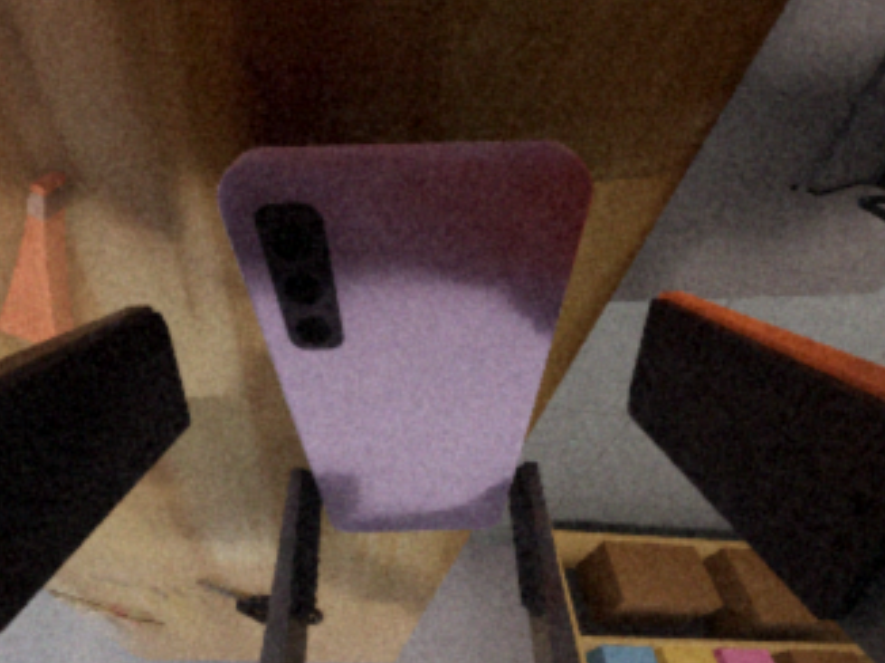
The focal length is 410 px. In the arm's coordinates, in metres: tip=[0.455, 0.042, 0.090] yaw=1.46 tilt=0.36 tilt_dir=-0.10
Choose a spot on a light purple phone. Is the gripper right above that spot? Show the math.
Light purple phone: at (367, 248)
Going straight down, the gripper lands at: (406, 306)
Gap right in the image ≈ -0.007 m
Gap up in the image ≈ 0.015 m
Image right, in the arm's axes = (cos(yaw), sin(yaw)) = (cos(1.46), sin(1.46)) = (0.111, 0.994)
Image up, in the arm's axes = (-sin(yaw), cos(yaw)) = (-0.994, 0.111)
Move = gap right × image right + gap up × image up = -0.007 × (0.111, 0.994) + 0.015 × (-0.994, 0.111) = (-0.016, -0.005) m
New position = tip + move = (0.455, 0.042) + (-0.016, -0.005) = (0.439, 0.037) m
Length of the move = √((-0.016)² + (-0.005)²) = 0.017 m
Lined up (within 0.02 m)? 0.017 < 0.02, so yes
